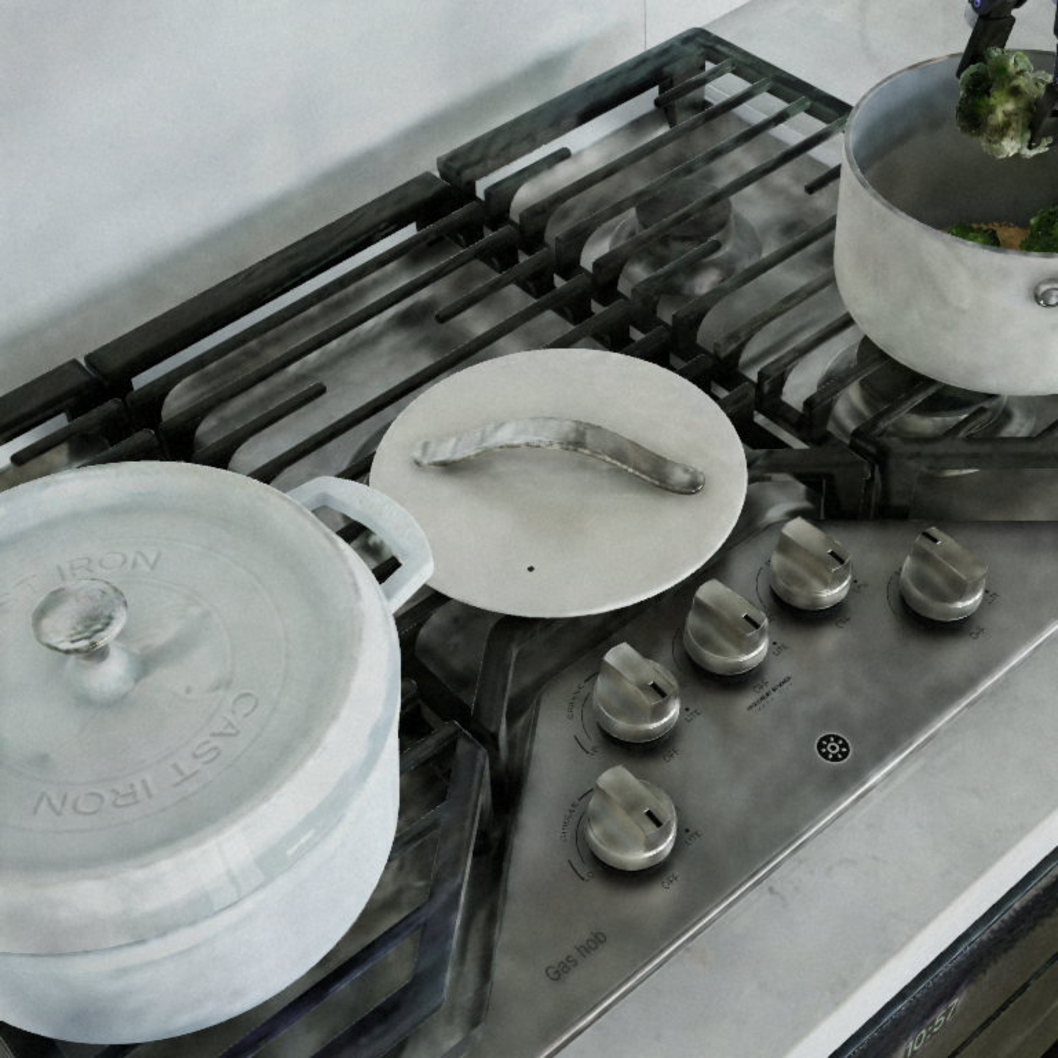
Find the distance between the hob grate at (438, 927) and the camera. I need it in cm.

74.8

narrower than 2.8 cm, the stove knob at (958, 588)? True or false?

False

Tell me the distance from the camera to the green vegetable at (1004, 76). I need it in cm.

87.6

